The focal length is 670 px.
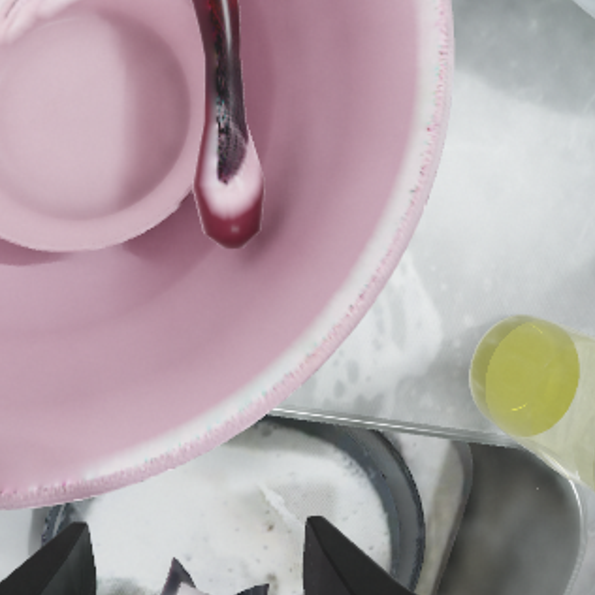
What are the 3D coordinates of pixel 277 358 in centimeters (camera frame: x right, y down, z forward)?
(-0.6, 1.8, 19.1)

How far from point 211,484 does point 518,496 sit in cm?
22.8

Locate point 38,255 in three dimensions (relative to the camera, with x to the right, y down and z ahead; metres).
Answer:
(-0.121, -0.021, 0.296)

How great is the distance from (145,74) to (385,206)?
0.516ft

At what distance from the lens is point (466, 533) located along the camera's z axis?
0.52 meters

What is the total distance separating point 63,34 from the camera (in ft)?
0.92

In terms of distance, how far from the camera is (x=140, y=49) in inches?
11.44

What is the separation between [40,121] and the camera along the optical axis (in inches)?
11.22

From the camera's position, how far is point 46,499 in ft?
0.56

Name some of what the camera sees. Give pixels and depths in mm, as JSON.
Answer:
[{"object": "small pink bowl", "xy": [12, 78], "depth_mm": 279}, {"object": "red utensil", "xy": [228, 142], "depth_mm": 239}]

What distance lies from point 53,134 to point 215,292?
114mm

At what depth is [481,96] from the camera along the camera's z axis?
0.34 m

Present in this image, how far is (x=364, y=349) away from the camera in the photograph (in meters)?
0.34

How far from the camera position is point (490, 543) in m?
0.49
